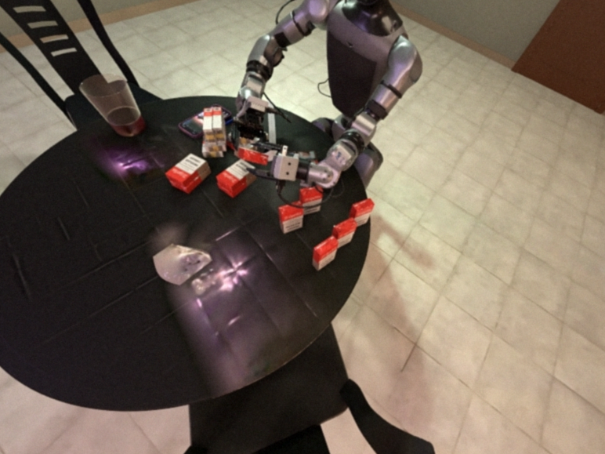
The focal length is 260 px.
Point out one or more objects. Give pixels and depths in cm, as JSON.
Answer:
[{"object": "translucent wrapper scrap", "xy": [180, 259], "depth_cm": 64.9}, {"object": "cigarette pack", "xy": [346, 234], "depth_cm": 63.1}, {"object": "glass", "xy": [103, 88], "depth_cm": 79.9}, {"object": "plastic chair", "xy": [70, 65], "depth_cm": 134.0}]

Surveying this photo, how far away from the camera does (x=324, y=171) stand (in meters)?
0.566

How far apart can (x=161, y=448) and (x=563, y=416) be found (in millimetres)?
1769

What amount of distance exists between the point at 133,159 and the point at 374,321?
1206 mm

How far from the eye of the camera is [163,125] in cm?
88.6

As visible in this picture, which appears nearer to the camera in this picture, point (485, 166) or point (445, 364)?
point (445, 364)

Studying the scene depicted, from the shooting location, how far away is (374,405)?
1143 mm

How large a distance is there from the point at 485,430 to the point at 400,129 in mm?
1946

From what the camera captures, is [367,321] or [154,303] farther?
[367,321]

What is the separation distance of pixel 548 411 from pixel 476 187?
133.7cm

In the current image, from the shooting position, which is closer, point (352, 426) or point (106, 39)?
point (352, 426)

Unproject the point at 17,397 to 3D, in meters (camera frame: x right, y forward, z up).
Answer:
(-1.093, 1.214, -0.664)

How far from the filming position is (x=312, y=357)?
2.713 feet

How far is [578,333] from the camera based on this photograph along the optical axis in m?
1.249

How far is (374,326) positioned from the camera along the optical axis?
129.7 cm

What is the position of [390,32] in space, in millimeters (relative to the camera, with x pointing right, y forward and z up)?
(217, 574, 466)

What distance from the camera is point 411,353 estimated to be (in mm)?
1234

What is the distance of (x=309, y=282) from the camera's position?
632 mm
